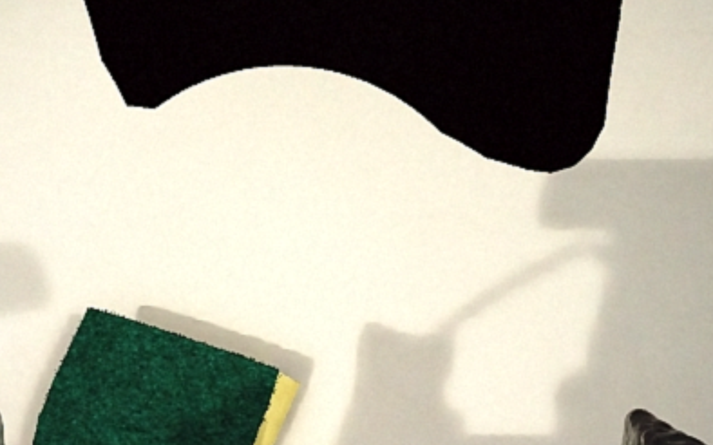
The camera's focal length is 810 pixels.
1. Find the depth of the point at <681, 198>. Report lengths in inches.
around 12.4 inches
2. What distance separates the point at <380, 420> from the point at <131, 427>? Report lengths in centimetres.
around 8.5 centimetres
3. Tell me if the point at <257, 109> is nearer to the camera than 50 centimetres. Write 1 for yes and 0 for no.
1
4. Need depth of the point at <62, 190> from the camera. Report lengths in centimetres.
around 31.5 centimetres
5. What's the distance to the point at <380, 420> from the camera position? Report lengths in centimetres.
around 27.8 centimetres
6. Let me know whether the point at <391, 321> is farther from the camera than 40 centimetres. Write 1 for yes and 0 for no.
0
